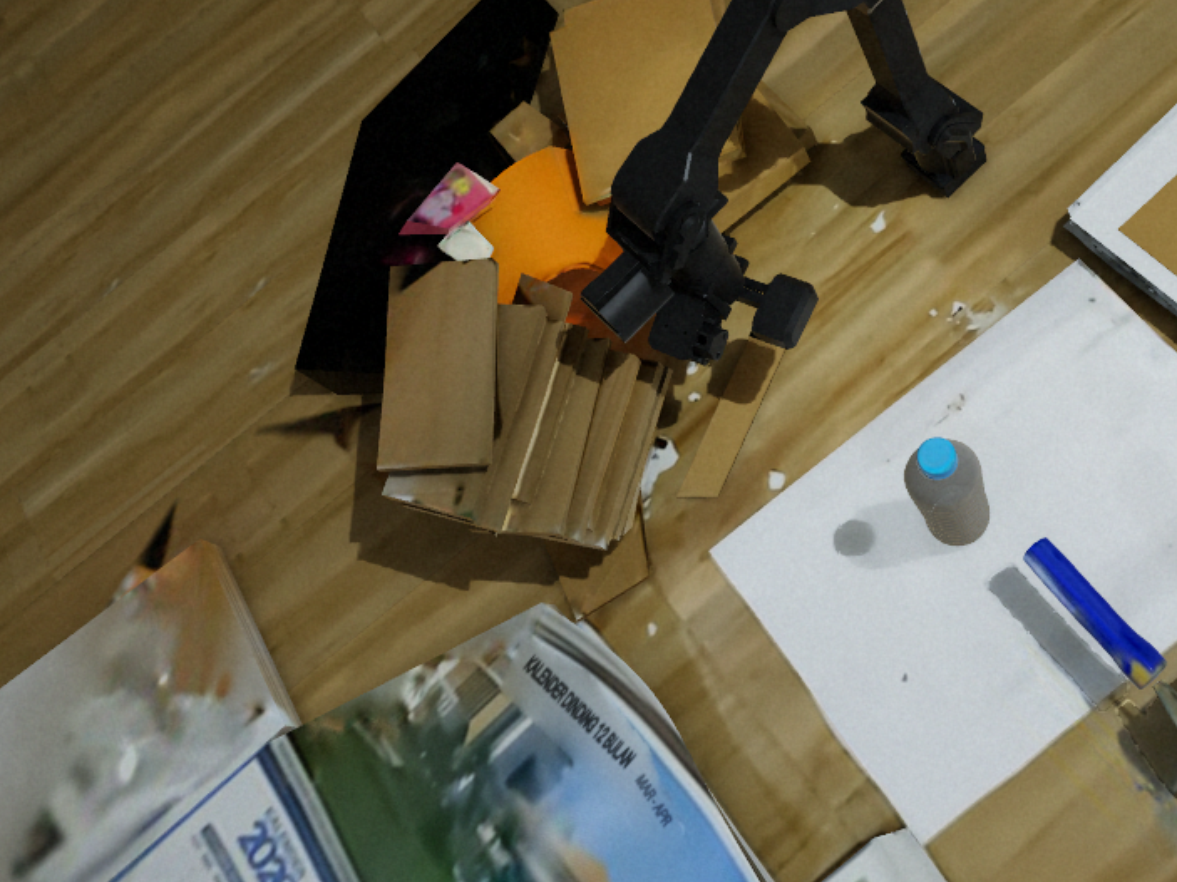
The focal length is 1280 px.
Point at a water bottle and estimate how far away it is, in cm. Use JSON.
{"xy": [960, 516], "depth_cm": 108.5}
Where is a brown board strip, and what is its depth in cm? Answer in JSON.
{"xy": [715, 442], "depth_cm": 131.6}
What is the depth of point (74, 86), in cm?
177.0
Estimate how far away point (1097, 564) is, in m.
1.17
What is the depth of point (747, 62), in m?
0.98
